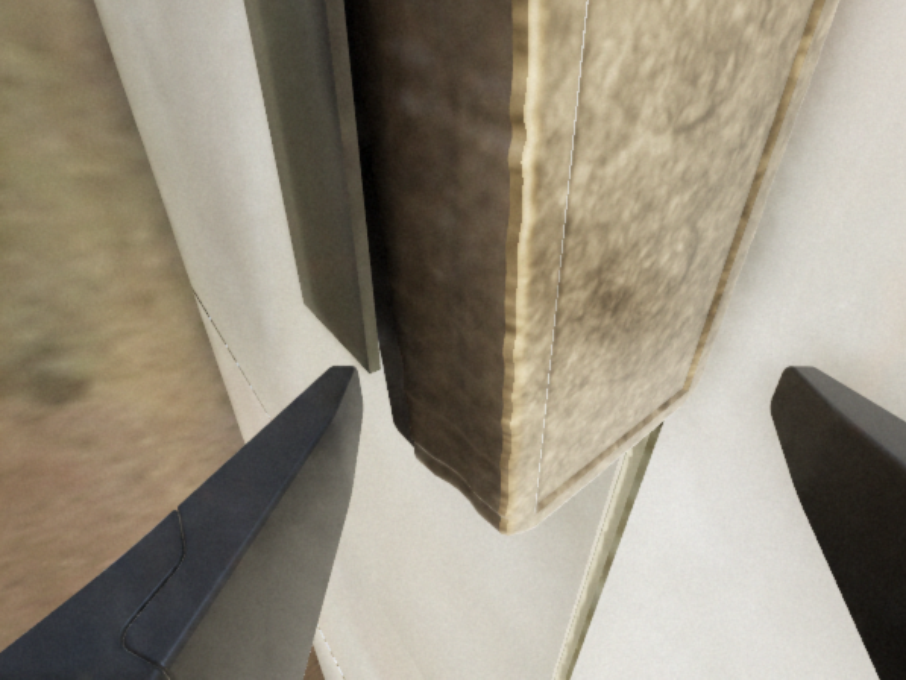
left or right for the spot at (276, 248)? left
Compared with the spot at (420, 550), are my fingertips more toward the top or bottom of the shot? top
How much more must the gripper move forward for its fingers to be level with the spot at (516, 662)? approximately 64 mm
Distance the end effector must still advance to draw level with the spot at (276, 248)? approximately 282 mm
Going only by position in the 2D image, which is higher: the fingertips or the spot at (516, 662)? the fingertips
